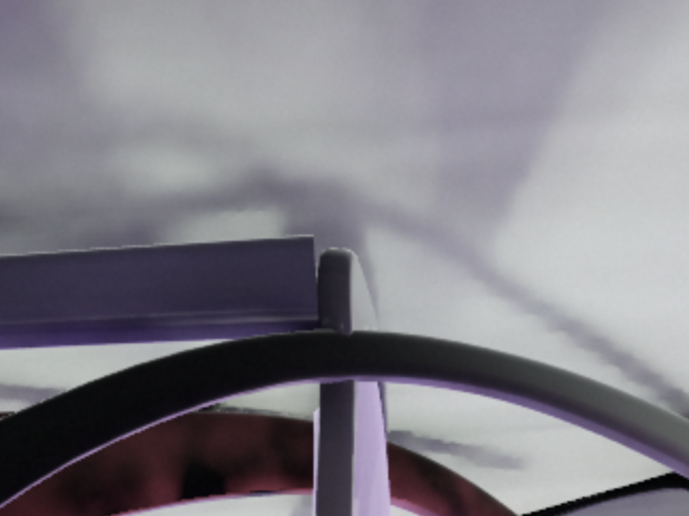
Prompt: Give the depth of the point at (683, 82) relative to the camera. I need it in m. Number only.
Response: 0.09

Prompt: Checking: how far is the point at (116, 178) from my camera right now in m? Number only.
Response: 0.09

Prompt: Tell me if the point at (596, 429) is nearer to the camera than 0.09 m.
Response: No

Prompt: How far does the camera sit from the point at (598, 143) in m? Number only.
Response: 0.10

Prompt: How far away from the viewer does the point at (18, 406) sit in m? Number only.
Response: 0.13

